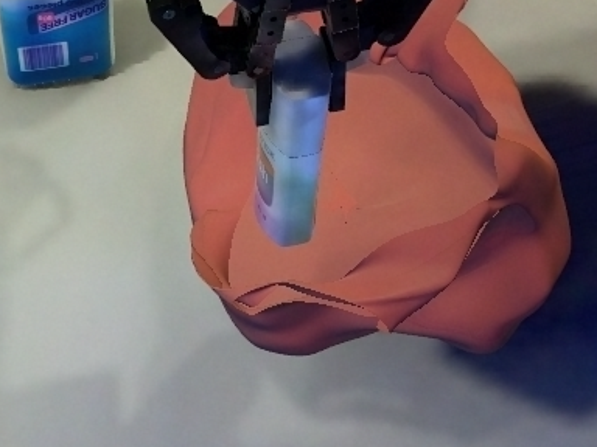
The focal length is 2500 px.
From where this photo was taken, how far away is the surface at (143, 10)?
1.38 metres.
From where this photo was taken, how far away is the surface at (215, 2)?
1.38 metres.
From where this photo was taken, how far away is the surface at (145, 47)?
1.36 metres.
